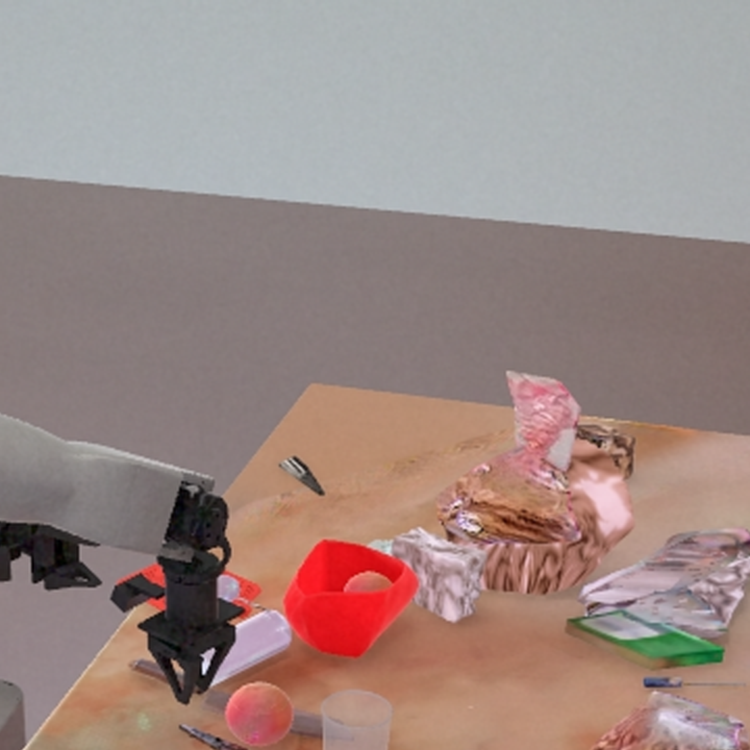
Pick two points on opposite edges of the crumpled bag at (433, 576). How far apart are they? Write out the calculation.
Physical size ≈ 9.2 cm
Edges: (423, 608), (446, 541)
Size in pixels = √((446 - 423)² + (608 - 541)²) = 71 px
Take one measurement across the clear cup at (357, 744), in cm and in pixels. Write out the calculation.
Physical size ≈ 6.8 cm
Edges: (322, 744), (387, 744)
Size in pixels = 387 - 322 = 65 px
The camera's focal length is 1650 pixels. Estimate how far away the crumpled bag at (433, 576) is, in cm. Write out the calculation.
Depth = focal length · physical size / size in pixels = 1650 · 9.2 / 71 = 213.8 cm
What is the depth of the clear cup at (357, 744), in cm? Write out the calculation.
Depth = focal length · physical size / size in pixels = 1650 · 6.8 / 65 = 172.6 cm
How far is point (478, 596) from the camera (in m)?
2.10
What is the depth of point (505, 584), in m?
2.17
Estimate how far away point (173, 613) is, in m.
1.76
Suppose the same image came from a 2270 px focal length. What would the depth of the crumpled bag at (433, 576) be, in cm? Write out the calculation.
Depth = focal length · physical size / size in pixels = 2270 · 9.2 / 71 = 294.1 cm
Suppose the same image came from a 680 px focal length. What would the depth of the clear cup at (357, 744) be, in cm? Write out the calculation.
Depth = focal length · physical size / size in pixels = 680 · 6.8 / 65 = 71.1 cm
